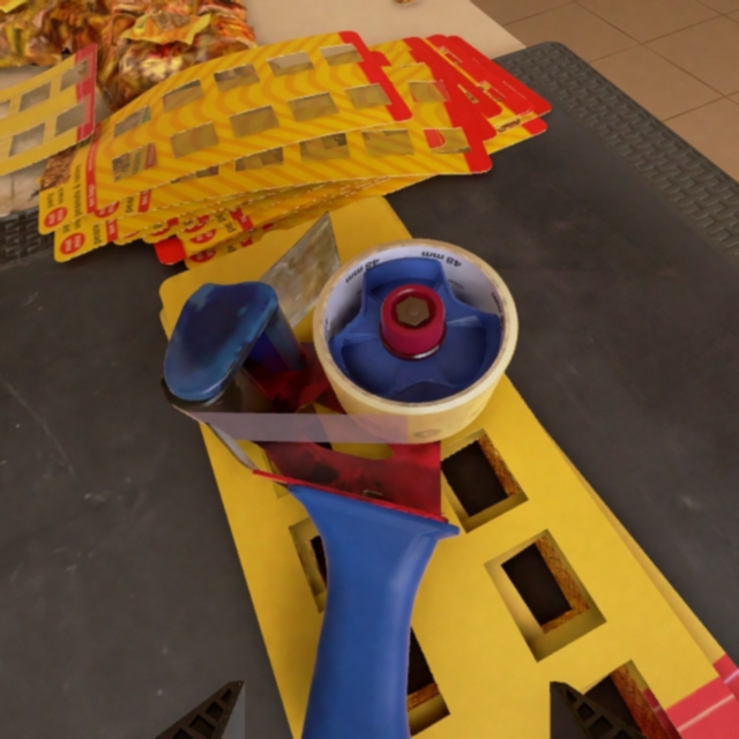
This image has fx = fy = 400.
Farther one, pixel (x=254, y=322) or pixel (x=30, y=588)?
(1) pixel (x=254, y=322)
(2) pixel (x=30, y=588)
2
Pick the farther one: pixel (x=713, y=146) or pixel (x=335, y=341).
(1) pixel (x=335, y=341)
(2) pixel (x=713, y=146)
2
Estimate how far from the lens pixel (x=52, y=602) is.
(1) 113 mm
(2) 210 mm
2
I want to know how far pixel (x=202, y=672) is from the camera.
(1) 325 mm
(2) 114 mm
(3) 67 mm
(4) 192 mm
4
